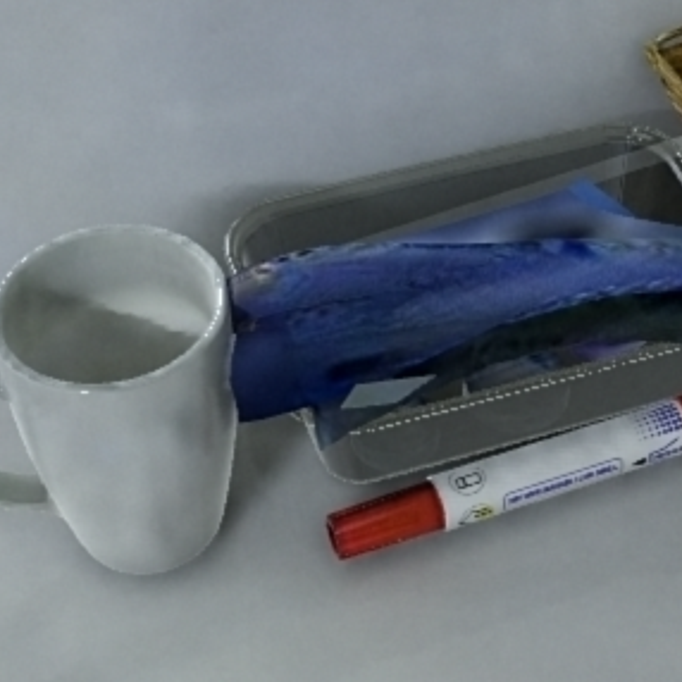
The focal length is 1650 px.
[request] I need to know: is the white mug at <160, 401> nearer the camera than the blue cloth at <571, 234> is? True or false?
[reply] true
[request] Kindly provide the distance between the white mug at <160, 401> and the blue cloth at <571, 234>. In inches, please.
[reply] 6.8 inches
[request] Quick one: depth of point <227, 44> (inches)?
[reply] 22.0 inches
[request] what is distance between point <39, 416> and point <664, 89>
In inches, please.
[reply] 12.1 inches
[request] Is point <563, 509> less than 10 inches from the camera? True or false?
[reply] false
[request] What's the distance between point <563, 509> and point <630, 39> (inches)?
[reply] 7.7 inches
